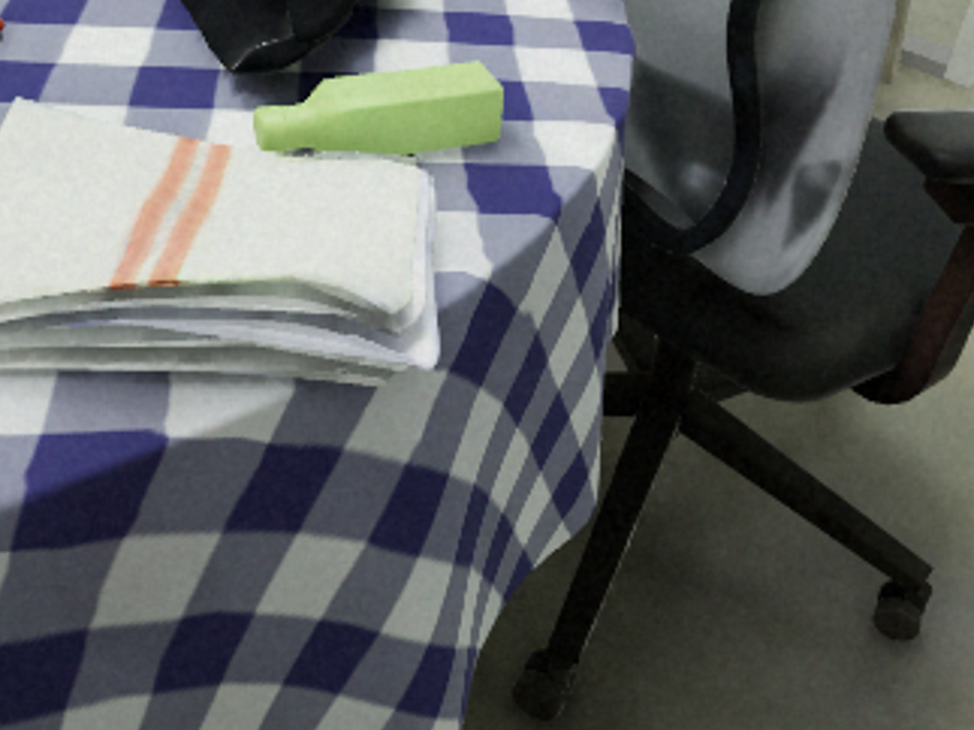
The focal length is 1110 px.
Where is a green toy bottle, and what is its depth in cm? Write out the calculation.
Location: (444, 116)
Opposite edges: (253, 130), (502, 100)
Apparent size = √((502 − 253)² + (130 − 100)²) = 251 px
Physical size ≈ 12.1 cm
Distance = focal length × physical size ÷ apparent size = 1110 × 12.1 ÷ 251 = 53.5 cm
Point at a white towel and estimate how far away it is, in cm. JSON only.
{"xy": [294, 269], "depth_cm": 39.2}
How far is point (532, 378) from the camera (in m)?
0.579
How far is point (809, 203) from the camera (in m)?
0.856
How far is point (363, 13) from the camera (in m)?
0.673
